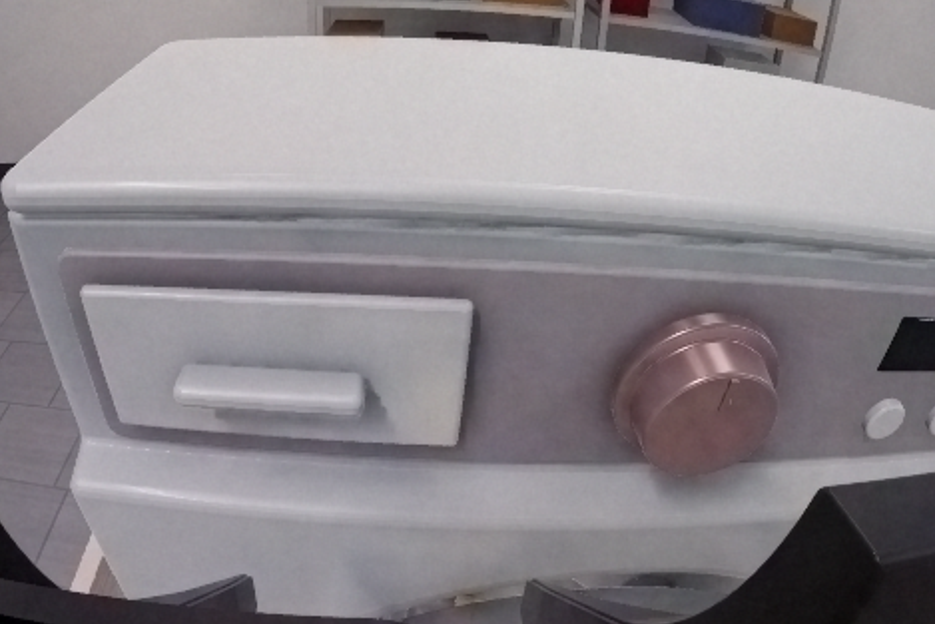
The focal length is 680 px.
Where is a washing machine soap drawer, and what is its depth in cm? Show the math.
Position in the image: (361, 349)
Endpoints: (99, 357), (466, 372)
Apparent span = √((466 − 99)² + (372 − 357)²) = 367 px
Real span ≈ 9.9 cm
Depth = focal length × real span / apparent span = 680 × 9.9 / 367 = 18.3 cm
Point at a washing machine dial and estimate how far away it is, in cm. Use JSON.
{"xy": [704, 411], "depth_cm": 15.6}
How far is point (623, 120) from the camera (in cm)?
18.7
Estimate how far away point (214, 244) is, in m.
0.161
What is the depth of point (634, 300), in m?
0.160
